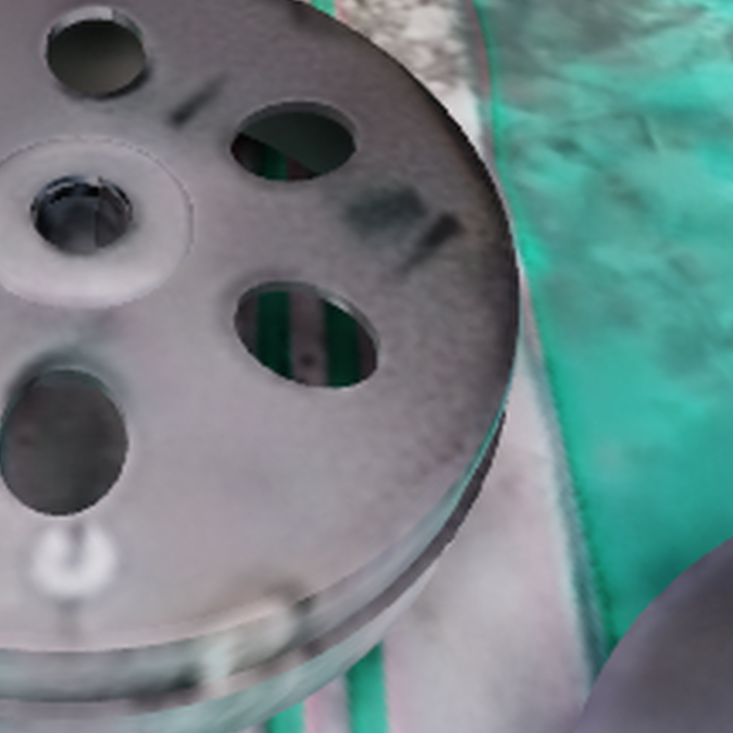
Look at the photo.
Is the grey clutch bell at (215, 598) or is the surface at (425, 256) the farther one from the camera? surface at (425, 256)
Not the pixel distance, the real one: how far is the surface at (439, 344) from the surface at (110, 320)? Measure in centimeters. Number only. 4.6
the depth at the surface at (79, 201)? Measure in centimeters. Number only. 17.2
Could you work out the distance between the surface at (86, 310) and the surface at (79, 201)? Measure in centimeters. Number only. 2.5
